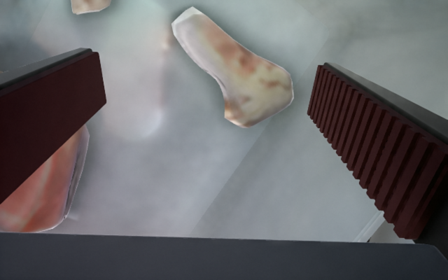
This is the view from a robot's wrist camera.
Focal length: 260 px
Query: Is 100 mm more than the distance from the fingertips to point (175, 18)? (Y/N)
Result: Y
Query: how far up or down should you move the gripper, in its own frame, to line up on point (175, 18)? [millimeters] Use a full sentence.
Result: In the gripper's frame, the vertical correction needed to align with point (175, 18) is 20 mm up.
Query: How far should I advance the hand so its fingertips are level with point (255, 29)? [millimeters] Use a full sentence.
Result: For the fingertips to be even with point (255, 29), the arm must advance 70 mm.
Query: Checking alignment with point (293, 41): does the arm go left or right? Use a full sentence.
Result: In the photo, point (293, 41) is found to the right of the gripper.
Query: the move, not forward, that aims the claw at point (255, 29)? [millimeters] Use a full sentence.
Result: The planar move that aligns the end effector with point (255, 29) is 28 mm right and 13 mm up.
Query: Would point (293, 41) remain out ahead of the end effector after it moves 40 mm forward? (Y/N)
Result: Y
